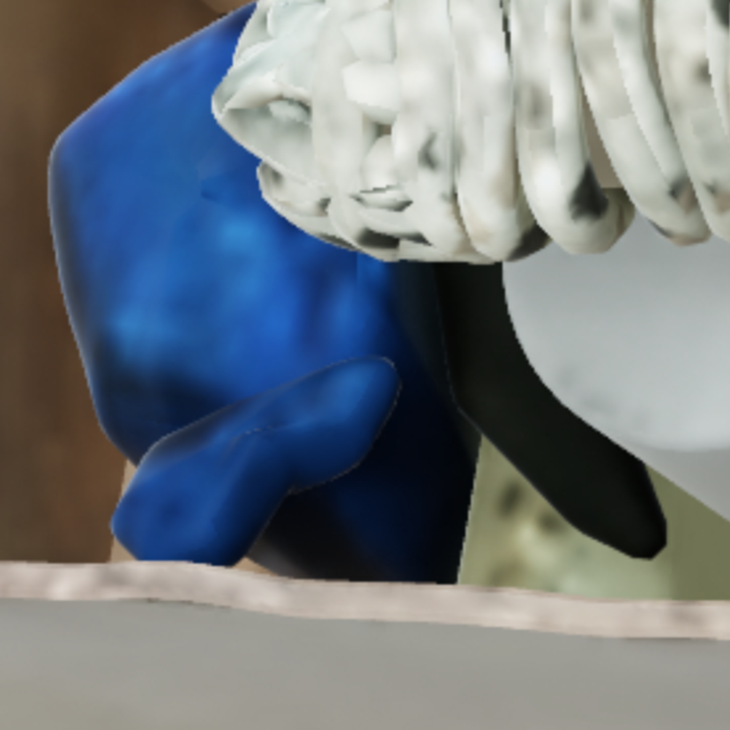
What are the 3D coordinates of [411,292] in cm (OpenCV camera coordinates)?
(0.5, -0.9, 42.5)

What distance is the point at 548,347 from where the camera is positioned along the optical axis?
38.0cm

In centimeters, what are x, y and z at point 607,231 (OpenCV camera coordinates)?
(2.3, -1.3, 34.7)

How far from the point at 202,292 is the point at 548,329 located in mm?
62

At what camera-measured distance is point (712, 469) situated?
376mm

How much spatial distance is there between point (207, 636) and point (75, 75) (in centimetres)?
17.2

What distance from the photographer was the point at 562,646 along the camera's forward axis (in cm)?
31.9

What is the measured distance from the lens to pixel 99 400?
44.2cm

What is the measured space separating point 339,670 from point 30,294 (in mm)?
144

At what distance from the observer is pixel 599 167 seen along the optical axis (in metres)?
0.347

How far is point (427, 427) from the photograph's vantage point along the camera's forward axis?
0.427 m

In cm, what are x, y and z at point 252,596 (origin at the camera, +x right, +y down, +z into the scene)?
(-1.0, 2.0, 31.8)

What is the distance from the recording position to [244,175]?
43.1 cm

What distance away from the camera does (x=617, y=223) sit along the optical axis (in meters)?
0.350

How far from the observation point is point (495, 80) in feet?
1.111

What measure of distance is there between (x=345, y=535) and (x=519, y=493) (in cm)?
2.2
